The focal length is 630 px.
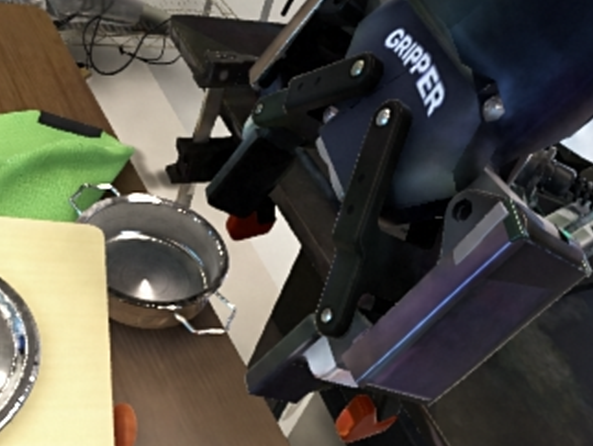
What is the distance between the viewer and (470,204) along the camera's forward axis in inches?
6.14

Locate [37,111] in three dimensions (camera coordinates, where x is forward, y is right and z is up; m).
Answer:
(0.502, -0.204, 0.085)

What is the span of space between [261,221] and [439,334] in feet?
1.931

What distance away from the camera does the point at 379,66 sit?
0.196 metres

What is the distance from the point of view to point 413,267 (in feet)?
0.613

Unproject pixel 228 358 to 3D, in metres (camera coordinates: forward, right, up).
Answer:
(0.389, -0.043, -0.087)

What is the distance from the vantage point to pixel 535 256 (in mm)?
143

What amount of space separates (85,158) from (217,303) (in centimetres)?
97.9

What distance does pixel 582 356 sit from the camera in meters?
0.492

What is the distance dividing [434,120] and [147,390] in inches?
9.82

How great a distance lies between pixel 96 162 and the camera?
0.448 m

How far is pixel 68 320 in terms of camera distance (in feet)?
0.790

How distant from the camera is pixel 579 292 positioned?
55.7 centimetres
